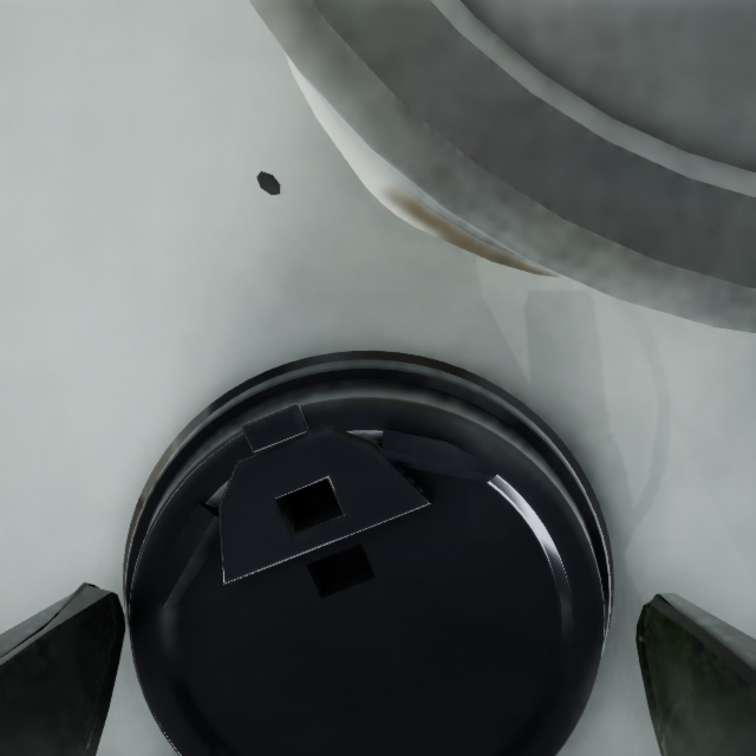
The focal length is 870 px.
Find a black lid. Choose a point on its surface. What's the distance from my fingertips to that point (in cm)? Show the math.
Where the fingertips would meet: pixel (375, 585), depth: about 14.1 cm
Black lid: pixel (399, 571), depth: about 14.8 cm
Ahead = object depth - fingertip depth = 14.8 - 14.1 = 0.7 cm
Right of the fingertips: about 0.4 cm
Down from the fingertips: about -0.1 cm
Distance = sqrt(ahead^2 + right^2 + down^2) = sqrt(0.7^2 + 0.4^2 + (-0.1)^2) = 0.8 cm
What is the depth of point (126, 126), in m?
0.150
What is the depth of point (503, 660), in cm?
15.0
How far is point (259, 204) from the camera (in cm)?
15.2
